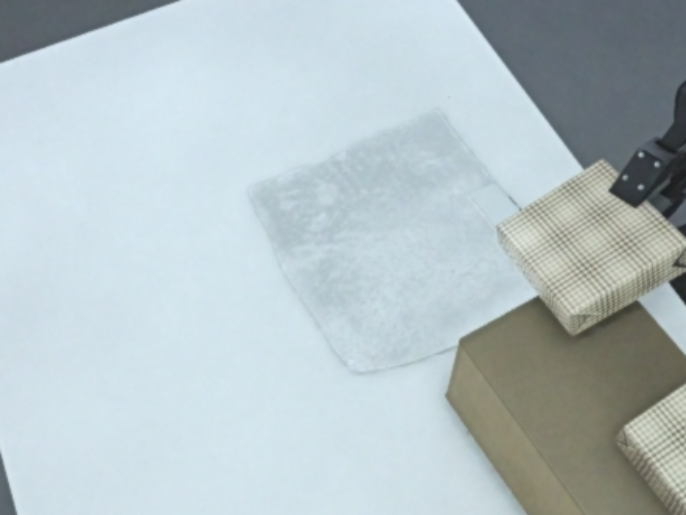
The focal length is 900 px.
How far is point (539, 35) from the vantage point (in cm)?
206.5

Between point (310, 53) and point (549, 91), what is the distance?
1.11 metres

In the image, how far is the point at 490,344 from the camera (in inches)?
26.41

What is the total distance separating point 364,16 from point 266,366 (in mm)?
435

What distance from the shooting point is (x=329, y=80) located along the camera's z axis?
3.182ft

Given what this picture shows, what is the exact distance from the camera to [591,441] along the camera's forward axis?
630 millimetres

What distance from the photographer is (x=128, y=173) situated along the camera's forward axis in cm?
92.3

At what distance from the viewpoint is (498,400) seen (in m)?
0.65

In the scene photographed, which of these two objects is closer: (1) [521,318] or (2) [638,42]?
(1) [521,318]

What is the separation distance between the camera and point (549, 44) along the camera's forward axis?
204.9cm

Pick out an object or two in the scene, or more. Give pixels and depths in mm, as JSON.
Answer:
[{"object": "beige plaid box", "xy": [570, 231], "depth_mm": 653}]

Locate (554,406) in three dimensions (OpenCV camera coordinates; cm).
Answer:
(15.2, 10.7, 64.4)

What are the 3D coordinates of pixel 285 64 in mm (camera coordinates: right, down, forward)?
(-63, -210, 985)

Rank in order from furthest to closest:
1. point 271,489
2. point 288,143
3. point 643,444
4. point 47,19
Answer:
1. point 47,19
2. point 288,143
3. point 271,489
4. point 643,444

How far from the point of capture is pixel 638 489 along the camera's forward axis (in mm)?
611

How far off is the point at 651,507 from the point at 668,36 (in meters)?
1.68

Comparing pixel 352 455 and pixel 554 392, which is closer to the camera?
pixel 554 392

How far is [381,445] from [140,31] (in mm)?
555
